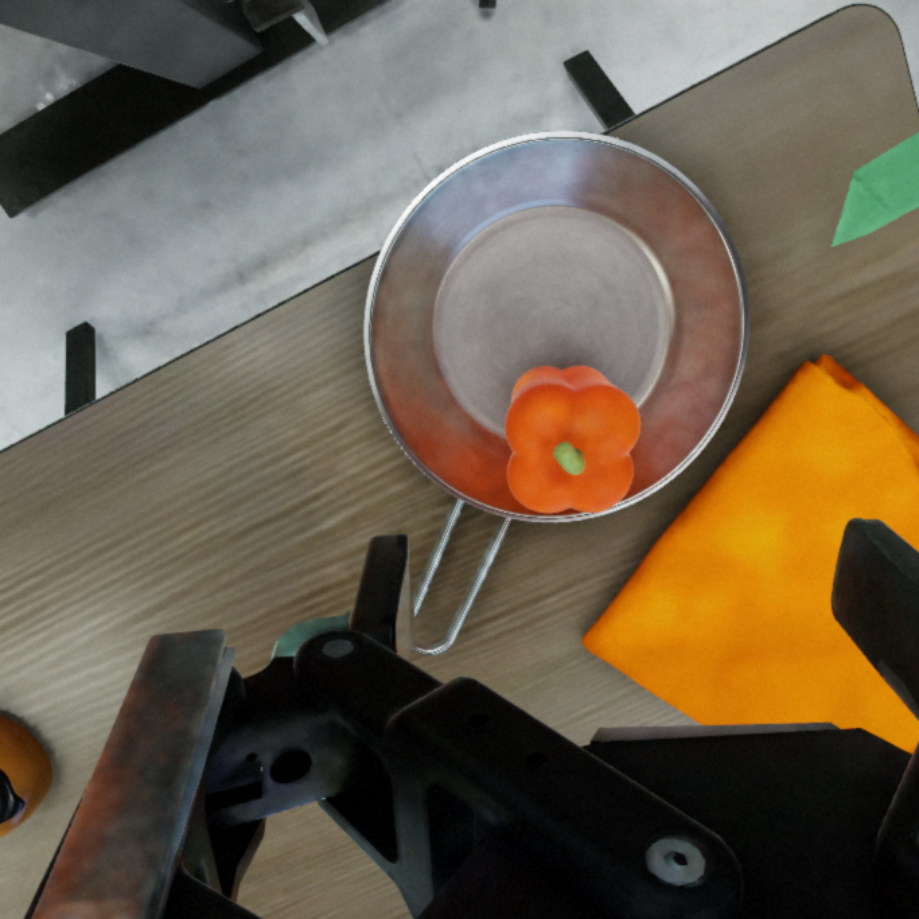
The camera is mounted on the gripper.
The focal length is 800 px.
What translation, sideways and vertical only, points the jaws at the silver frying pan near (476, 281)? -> left: 27 mm and up: 35 mm
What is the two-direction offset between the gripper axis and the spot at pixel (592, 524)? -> right: 20 mm and down: 64 mm
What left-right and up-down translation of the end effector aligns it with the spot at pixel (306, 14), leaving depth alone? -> left: 105 mm and up: 141 mm
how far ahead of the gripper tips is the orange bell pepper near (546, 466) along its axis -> 93 mm
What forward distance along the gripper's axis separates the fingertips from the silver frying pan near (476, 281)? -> 150 mm
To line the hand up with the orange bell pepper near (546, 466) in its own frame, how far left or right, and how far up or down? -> left: 5 mm and down: 16 mm
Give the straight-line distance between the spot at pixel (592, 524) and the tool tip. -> 166 mm
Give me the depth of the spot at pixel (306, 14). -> 387 mm
